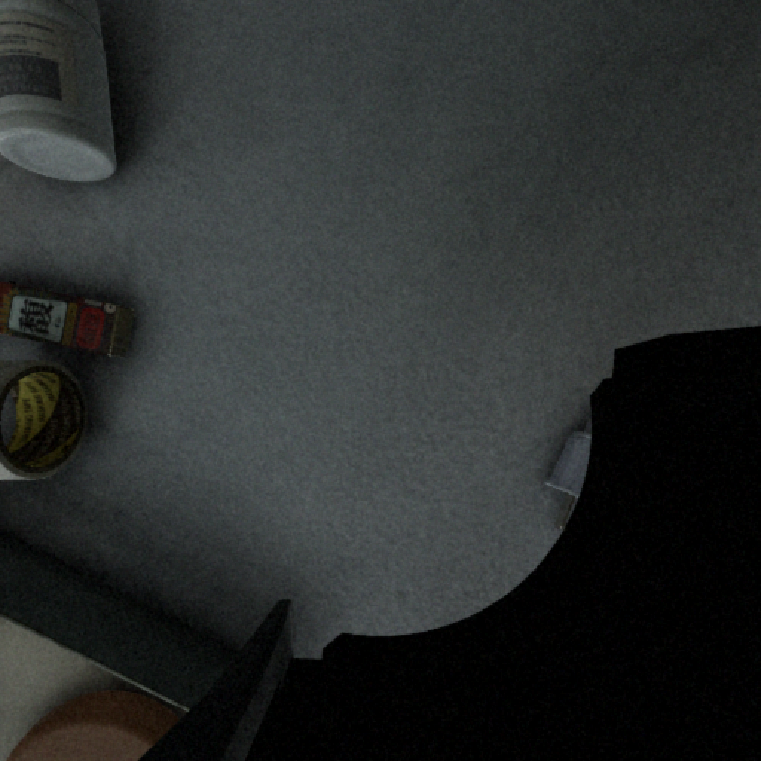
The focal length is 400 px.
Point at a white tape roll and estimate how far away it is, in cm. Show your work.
Location: (55, 442)
Edges: (43, 359), (43, 478)
Span in pixels = 478 - 359 = 119 px
Real span ≈ 5.0 cm
Distance from the camera = focal length * real span / span in pixels = 400 * 5.0 / 119 = 16.8 cm
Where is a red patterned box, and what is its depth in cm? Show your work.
Location: (95, 335)
Edges: (57, 346), (68, 295)
Span in pixels = sqrt((68 - 57)^2 + (346 - 295)^2) = 52 px
Real span ≈ 2.3 cm
Distance from the camera = focal length * real span / span in pixels = 400 * 2.3 / 52 = 17.7 cm
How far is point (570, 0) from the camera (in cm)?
18.9
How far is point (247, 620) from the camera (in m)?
0.20
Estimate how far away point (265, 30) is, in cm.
18.9
